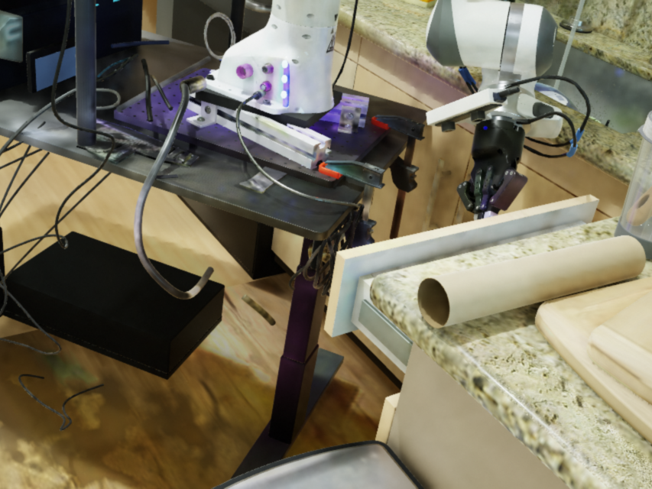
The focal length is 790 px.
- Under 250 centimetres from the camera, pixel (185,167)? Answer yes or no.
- yes
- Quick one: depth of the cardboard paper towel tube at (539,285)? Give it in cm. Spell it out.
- seventy-eight centimetres
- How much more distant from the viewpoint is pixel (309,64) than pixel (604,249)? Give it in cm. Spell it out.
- forty-four centimetres
